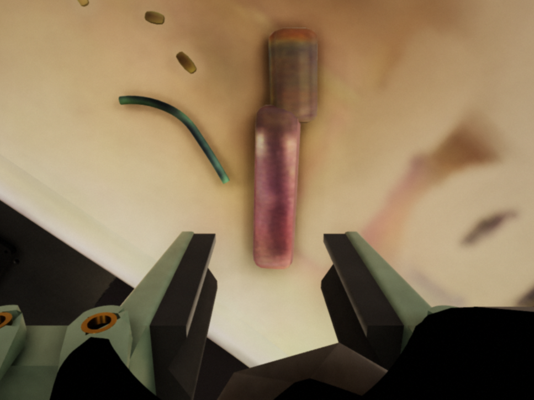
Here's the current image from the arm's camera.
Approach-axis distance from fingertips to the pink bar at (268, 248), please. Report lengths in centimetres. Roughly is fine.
3 cm
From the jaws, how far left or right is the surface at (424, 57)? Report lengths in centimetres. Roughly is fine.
right by 6 cm
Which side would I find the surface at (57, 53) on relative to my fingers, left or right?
left
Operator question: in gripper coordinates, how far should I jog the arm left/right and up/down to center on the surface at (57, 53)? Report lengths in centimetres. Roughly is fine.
left by 9 cm; up by 7 cm
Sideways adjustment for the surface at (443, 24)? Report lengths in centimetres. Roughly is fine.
right by 7 cm
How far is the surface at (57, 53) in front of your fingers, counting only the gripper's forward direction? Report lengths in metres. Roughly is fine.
0.04 m
